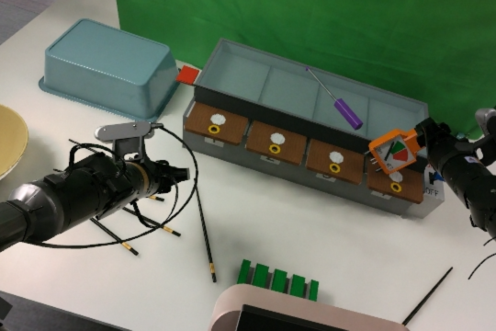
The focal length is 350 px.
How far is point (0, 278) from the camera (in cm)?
59.5
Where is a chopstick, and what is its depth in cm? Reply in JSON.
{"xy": [426, 298], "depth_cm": 72.1}
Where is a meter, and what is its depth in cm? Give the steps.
Position in the image: (389, 149)
Edges: (385, 134), (403, 167)
Apparent span = √((403 - 385)² + (167 - 134)²) = 38 px
Actual span ≈ 7.7 cm
Depth = focal length × actual span / apparent span = 350 × 7.7 / 38 = 70.9 cm
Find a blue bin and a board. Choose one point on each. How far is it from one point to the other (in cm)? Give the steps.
Blue bin: at (88, 67), depth ≈ 79.1 cm
Board: at (207, 118), depth ≈ 73.8 cm
Offset across the image ≈ 30.1 cm
Depth offset = 79.1 - 73.8 = 5.3 cm
Distance = √(offset across the image² + depth offset²) = √(30.1² + 5.3²) = 30.6 cm
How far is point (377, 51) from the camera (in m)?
0.862
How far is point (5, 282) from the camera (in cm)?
59.2
